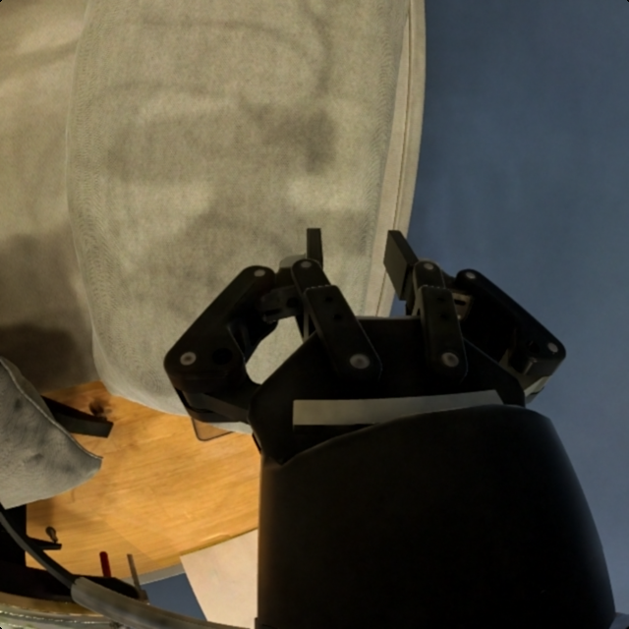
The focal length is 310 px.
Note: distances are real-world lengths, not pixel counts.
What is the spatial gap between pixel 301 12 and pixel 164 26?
0.10 meters

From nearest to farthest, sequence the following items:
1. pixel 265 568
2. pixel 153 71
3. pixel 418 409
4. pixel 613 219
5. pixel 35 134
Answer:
pixel 265 568, pixel 418 409, pixel 153 71, pixel 613 219, pixel 35 134

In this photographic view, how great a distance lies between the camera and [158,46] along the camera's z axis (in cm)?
13.6

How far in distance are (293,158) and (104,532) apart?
195.3cm

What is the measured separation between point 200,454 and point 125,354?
3.876ft

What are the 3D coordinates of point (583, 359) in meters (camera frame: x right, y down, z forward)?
(0.277, 0.046, 0.226)

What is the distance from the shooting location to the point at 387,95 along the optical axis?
18.7 cm

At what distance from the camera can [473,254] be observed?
1.068 feet

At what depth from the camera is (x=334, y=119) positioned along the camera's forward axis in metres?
0.18

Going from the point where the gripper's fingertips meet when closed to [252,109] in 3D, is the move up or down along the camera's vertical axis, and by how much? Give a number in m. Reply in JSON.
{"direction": "up", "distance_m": 0.097}

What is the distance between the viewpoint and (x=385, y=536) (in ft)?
0.10

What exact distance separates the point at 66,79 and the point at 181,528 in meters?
2.04

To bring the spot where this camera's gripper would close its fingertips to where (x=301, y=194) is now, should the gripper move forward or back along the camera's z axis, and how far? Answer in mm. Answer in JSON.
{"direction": "forward", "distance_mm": 37}

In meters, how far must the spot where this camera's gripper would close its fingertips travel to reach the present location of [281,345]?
0.12

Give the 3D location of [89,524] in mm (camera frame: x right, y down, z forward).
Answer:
(-1175, 1097, 1018)

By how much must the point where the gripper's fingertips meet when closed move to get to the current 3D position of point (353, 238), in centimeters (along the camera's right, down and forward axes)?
(0.9, -1.9, 6.3)

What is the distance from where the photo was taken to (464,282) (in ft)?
0.38

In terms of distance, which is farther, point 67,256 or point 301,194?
point 67,256

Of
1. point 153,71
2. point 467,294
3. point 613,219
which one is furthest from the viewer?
point 613,219

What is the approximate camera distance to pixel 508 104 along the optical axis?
223 millimetres

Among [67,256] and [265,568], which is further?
[67,256]

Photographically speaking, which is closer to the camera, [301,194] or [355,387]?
[355,387]

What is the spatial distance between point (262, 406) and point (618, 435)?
368 mm

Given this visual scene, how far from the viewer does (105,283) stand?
226mm

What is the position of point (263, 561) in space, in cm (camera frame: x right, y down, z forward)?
(-0.9, 4.4, 4.1)

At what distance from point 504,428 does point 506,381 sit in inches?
1.94

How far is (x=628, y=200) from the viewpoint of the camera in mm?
153
